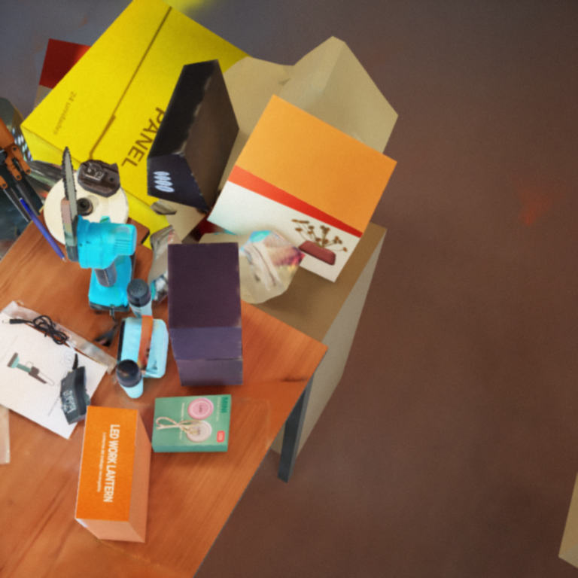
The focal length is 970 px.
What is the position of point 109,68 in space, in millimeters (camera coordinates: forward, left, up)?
(2209, 410, 503)

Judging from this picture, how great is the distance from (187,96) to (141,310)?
0.369 metres

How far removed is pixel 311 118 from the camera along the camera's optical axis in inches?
64.31

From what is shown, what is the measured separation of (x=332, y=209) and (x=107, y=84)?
2.737 feet

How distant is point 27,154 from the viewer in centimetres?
248.7

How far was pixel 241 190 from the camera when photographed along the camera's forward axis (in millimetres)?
1630

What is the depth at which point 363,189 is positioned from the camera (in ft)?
5.327

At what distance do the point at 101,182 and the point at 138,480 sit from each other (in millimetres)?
582

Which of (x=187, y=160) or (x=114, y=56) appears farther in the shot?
(x=114, y=56)

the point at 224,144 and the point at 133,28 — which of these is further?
the point at 133,28

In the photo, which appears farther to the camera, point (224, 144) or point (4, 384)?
point (224, 144)

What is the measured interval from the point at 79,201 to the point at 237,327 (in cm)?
50.0

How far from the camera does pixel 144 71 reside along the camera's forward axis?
86.97 inches

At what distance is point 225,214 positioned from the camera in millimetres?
1720

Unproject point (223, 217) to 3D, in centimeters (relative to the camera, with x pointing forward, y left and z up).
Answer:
(172.9, 11.6, 12.8)

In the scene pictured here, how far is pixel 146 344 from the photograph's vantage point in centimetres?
156.2

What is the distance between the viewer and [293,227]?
167.0 centimetres
